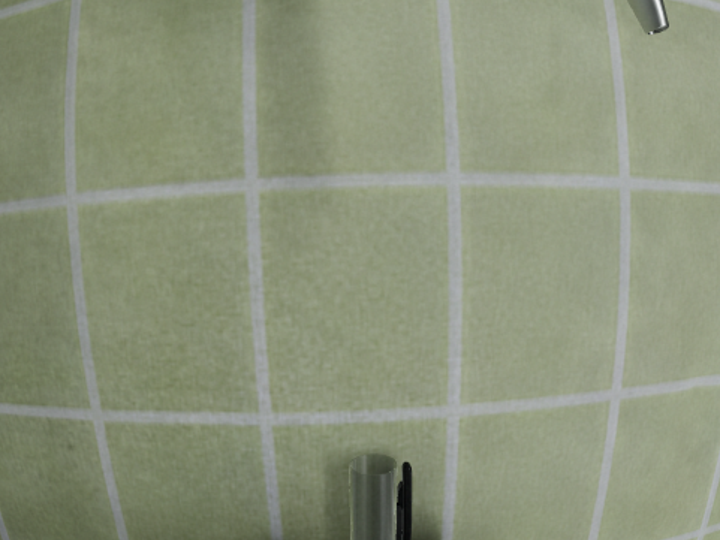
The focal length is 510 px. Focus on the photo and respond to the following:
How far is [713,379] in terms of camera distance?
10.6 centimetres

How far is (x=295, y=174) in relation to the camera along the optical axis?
0.097 metres

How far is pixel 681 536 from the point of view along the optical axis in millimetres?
111

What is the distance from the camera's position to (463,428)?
104mm

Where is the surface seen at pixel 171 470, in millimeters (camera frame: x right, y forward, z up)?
(-42, 103, -45)

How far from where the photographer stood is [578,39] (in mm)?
96

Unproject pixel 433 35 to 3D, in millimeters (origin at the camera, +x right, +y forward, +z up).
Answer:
(15, 95, 47)

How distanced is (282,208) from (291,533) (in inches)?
2.82

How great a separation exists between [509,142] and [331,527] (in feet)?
0.299

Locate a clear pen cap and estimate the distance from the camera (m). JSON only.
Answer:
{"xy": [389, 536], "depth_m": 0.096}

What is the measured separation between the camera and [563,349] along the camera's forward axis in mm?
103

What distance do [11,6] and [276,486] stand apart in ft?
0.418

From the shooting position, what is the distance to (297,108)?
0.313 ft

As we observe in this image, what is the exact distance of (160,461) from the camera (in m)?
0.102

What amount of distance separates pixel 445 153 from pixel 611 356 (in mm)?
58
